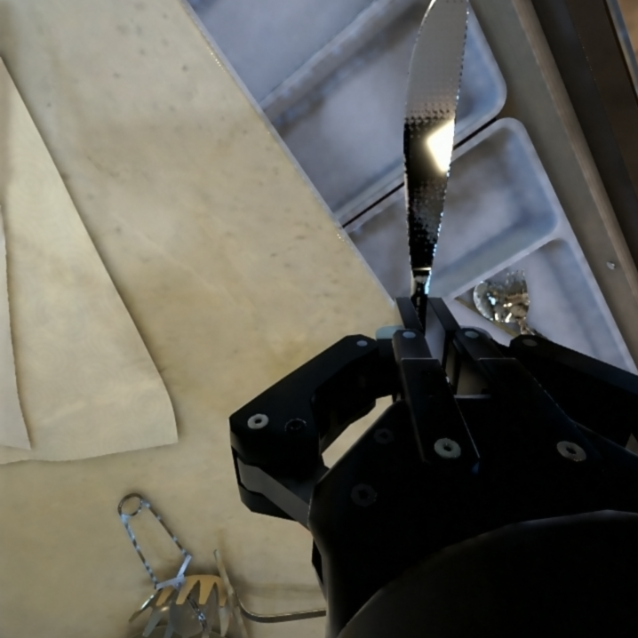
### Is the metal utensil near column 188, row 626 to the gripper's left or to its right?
Left

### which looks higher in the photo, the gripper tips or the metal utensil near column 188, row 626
The gripper tips

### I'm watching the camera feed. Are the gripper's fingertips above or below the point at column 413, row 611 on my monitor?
Above

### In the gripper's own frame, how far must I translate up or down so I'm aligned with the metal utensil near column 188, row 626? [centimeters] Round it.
Down: 31 cm

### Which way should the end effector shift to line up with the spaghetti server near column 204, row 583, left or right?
Left

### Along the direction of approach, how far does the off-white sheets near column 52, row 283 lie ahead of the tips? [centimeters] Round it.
6 cm

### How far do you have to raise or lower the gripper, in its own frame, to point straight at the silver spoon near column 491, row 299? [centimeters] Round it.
Down: 8 cm

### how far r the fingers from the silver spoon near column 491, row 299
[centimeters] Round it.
27 cm

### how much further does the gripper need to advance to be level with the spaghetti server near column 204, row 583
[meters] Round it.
0.03 m

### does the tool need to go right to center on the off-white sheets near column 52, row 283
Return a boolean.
False

